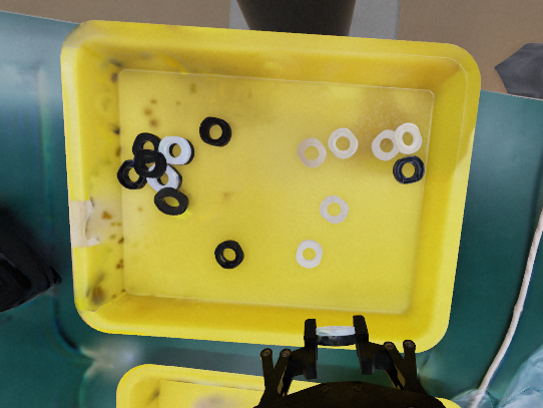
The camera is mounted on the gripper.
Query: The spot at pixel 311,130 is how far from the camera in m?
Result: ~0.217 metres
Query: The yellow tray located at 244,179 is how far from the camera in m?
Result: ~0.234 metres
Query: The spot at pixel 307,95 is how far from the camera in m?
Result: ~0.215 metres
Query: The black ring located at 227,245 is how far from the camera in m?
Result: ~0.234 metres
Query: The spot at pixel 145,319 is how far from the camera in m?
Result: ~0.240 metres
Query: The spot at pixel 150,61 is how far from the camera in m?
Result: ~0.232 metres
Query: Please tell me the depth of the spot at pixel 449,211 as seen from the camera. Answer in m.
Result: ~0.172 metres
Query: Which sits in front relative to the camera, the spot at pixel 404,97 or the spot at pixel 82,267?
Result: The spot at pixel 404,97
